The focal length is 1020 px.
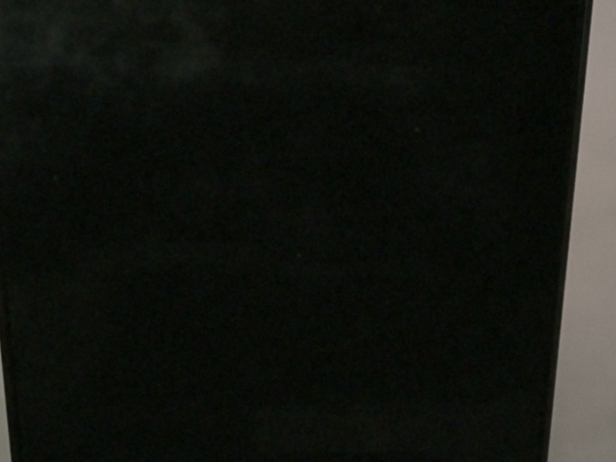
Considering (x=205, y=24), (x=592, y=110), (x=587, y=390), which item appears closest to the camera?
(x=205, y=24)

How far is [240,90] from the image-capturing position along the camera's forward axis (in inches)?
4.62

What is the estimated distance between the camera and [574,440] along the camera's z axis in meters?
0.244

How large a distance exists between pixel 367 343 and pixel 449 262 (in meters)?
0.015

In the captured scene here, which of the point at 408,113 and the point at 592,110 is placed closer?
the point at 408,113

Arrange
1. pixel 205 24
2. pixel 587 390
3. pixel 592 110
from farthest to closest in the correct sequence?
pixel 592 110 → pixel 587 390 → pixel 205 24

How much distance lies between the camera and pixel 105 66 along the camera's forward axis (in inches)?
4.57

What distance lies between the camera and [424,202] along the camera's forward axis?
12.3 centimetres

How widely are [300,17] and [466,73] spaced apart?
0.066 ft

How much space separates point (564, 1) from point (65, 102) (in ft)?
0.191

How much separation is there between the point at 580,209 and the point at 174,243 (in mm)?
174

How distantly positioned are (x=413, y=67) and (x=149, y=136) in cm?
3.2

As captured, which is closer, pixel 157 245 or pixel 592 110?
pixel 157 245

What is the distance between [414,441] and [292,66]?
0.052 meters

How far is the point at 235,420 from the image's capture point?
0.133 m

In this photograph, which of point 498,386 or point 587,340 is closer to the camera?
point 498,386

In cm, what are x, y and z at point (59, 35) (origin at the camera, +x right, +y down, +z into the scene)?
(-2.8, -2.2, 11.5)

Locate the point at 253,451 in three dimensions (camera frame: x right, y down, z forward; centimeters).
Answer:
(-0.7, 2.9, 13.5)

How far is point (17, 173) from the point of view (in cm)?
12.1

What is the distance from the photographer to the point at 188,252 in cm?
12.5

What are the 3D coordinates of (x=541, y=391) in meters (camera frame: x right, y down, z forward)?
(0.030, 0.021, 0.132)

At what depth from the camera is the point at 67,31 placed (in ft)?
0.376

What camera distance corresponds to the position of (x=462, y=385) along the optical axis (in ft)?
0.432
